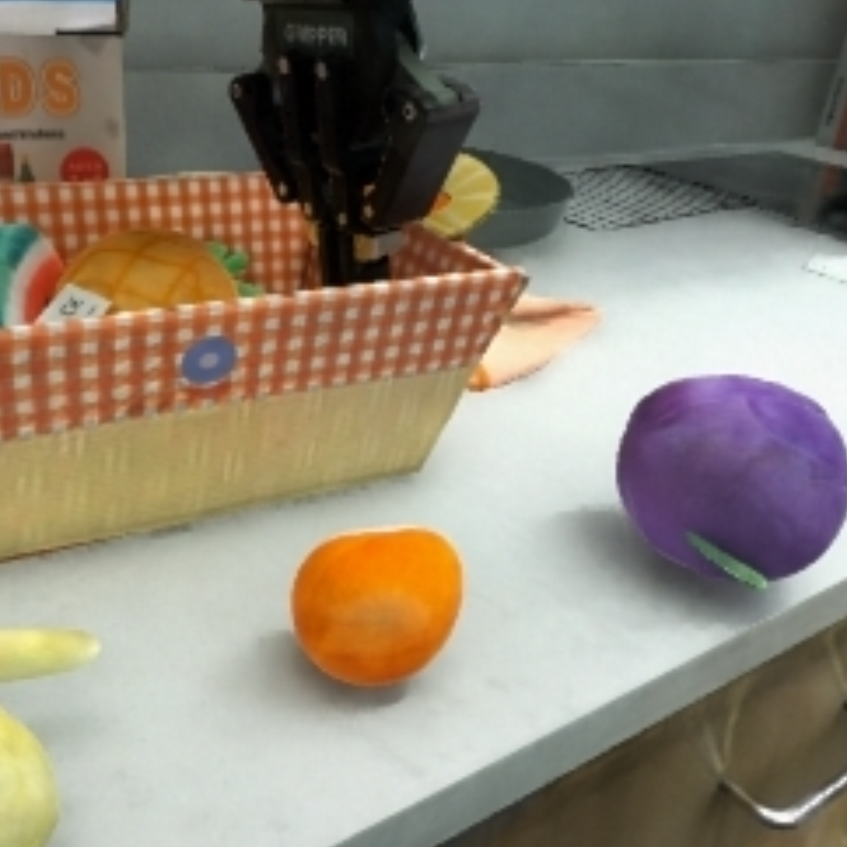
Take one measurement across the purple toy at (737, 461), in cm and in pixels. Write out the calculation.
True span ≈ 7.6 cm
Endpoints: (712, 576), (756, 378)
Span in the image = √((756 − 712)² + (576 − 378)²) = 203 px
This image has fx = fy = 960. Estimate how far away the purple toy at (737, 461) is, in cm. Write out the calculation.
Depth = focal length × true span ÷ span in the image = 960 × 7.6 ÷ 203 = 35.9 cm
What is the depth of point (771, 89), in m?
1.238
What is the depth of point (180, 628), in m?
0.332
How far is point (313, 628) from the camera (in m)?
0.293
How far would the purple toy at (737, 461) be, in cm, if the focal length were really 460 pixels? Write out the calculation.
Depth = focal length × true span ÷ span in the image = 460 × 7.6 ÷ 203 = 17.2 cm
